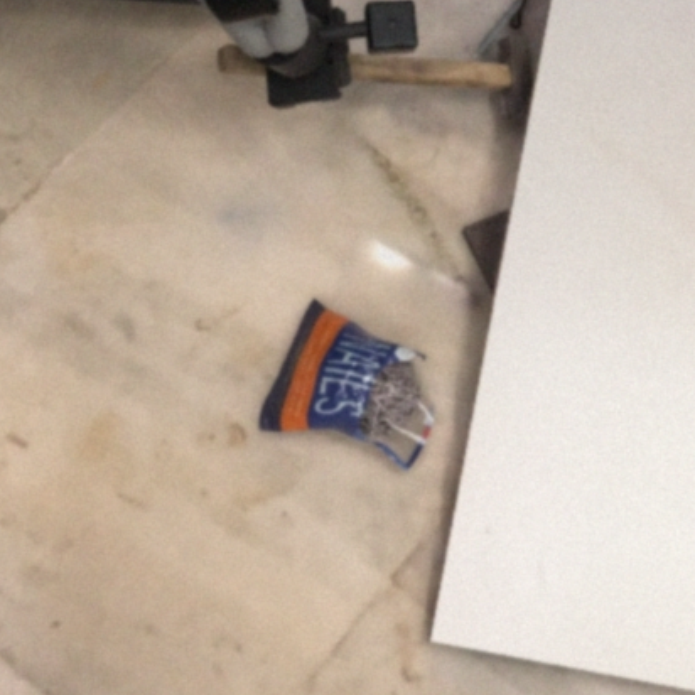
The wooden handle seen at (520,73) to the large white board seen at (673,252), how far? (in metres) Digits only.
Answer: 0.24
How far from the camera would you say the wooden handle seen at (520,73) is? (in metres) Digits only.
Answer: 1.52
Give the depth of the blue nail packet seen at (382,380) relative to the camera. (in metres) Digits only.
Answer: 1.47
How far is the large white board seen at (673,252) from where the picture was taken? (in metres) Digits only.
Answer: 1.46
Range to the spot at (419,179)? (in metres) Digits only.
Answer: 1.53
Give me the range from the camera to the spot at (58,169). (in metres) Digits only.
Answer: 1.51
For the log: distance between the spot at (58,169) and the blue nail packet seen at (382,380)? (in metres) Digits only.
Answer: 0.37
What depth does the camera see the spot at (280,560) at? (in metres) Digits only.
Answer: 1.43
